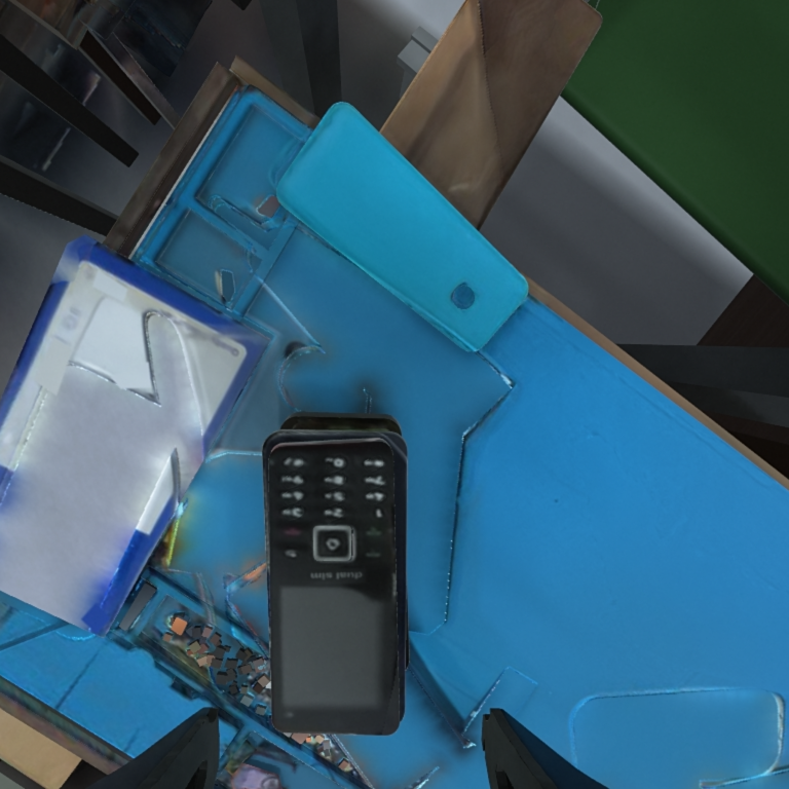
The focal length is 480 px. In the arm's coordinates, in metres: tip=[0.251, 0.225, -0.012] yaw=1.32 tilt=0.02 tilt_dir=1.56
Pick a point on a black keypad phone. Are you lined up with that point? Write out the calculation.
Black keypad phone: at (314, 603)
Spot straight below the gripper: (352, 593)
Offset right in the picture ≈ -0.015 m
Offset up in the picture ≈ -0.004 m
Picture right, in the arm's axes = (cos(yaw), sin(yaw)) = (cos(1.32), sin(1.32)) = (0.248, 0.969)
Picture up, in the arm's axes = (-sin(yaw), cos(yaw)) = (-0.969, 0.248)
Move = offset right · picture right + offset up · picture up = -0.015 · (0.248, 0.969) + (-0.004) · (-0.969, 0.248) = (0.000, -0.016) m
Goal = tip + move = (0.251, 0.225) + (0.000, -0.016) = (0.251, 0.209) m
Length of the move = √(0.000² + (-0.016)²) = 0.016 m
Lined up (within 0.02 m)? 0.016 < 0.02, so yes
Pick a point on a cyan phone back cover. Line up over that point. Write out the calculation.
Cyan phone back cover: at (375, 198)
Spot straight below the gripper: (352, 593)
Offset right in the picture ≈ 0.012 m
Offset up in the picture ≈ 0.172 m
Picture right, in the arm's axes = (cos(yaw), sin(yaw)) = (cos(1.32), sin(1.32)) = (0.248, 0.969)
Picture up, in the arm's axes = (-sin(yaw), cos(yaw)) = (-0.969, 0.248)
Move = offset right · picture right + offset up · picture up = 0.012 · (0.248, 0.969) + 0.172 · (-0.969, 0.248) = (-0.164, 0.054) m
Goal = tip + move = (0.251, 0.225) + (-0.164, 0.054) = (0.087, 0.279) m
Length of the move = √((-0.164)² + 0.054²) = 0.173 m
Lined up before moving (within 0.02 m)? 0.173 ≥ 0.02, so no
